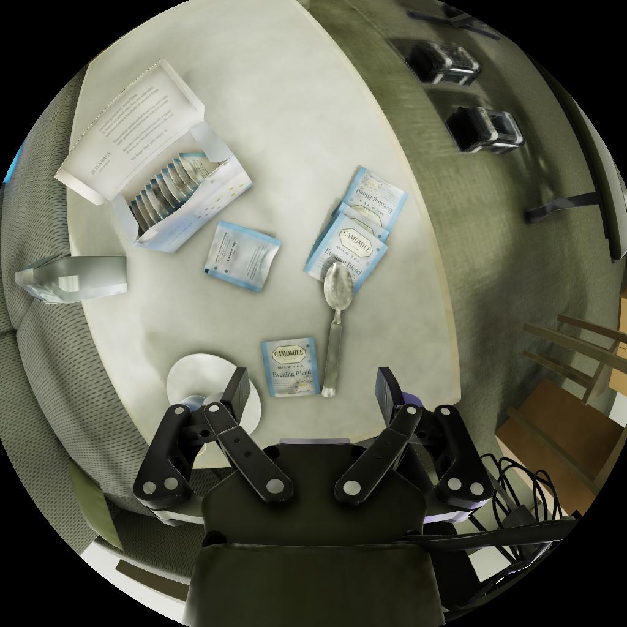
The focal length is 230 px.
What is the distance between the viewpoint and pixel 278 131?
8.84 inches

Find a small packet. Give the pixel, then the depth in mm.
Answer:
(239,259), 252 mm

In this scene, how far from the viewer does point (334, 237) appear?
0.243 m

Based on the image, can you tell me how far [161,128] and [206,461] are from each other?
46.9 cm

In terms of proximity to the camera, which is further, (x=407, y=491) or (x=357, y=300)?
(x=357, y=300)

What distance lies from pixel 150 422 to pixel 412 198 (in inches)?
20.61

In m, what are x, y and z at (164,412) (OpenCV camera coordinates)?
(-0.241, 0.160, 0.298)

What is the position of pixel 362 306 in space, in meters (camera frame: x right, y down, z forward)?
(0.057, -0.008, 0.268)

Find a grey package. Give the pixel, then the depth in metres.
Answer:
(73, 283), 0.155 metres

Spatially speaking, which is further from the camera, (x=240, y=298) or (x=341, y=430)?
(x=341, y=430)

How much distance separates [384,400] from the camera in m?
0.132

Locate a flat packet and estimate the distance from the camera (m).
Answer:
[289, 378], 0.279 m

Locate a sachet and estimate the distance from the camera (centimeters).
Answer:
(361, 192), 23.8 centimeters

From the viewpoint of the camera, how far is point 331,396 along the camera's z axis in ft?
0.909

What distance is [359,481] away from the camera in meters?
0.066

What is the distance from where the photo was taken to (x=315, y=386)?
0.932 feet

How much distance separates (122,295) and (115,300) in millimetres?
19

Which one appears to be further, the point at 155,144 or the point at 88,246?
the point at 88,246

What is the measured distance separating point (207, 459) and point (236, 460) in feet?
1.142

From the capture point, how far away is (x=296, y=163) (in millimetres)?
234

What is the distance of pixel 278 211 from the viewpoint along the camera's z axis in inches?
9.68

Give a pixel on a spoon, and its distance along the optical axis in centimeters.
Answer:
[333,294], 26.0 centimeters
